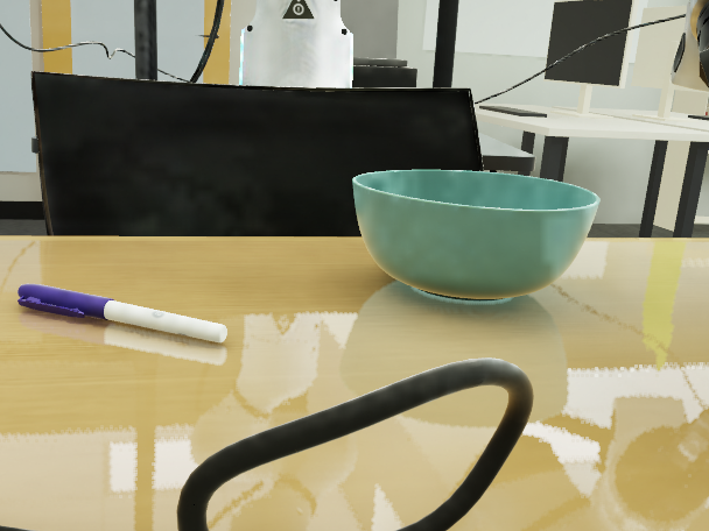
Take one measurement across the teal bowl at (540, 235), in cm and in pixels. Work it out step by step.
Real size ≈ 14.8 cm
Edges: (359, 228), (583, 242)
Apparent size = √((583 - 359)² + (242 - 228)²) = 224 px
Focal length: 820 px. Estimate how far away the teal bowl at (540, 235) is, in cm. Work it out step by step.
Distance from the camera = focal length × real size / apparent size = 820 × 14.8 / 224 = 54.2 cm
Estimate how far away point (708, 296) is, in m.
0.61
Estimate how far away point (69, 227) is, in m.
0.70
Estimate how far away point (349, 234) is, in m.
0.85
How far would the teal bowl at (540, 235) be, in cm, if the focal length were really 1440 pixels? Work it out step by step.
Distance from the camera = focal length × real size / apparent size = 1440 × 14.8 / 224 = 95.1 cm
